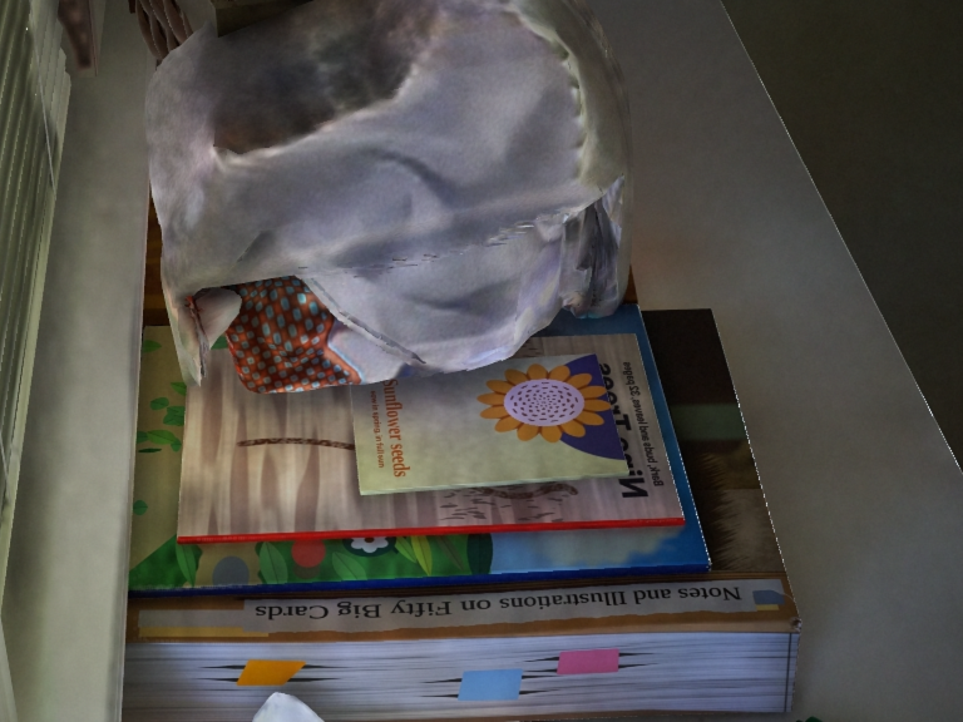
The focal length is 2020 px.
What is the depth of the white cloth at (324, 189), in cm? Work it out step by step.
Real size ≈ 23.2 cm
Edges: (153, 197), (632, 177)
Size in the image = √((632 - 153)² + (197 - 177)²) = 479 px
Distance = focal length · real size / size in the image = 2020 · 23.2 / 479 = 97.8 cm
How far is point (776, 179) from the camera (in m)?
1.267
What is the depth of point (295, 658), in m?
0.857
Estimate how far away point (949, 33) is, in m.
1.670
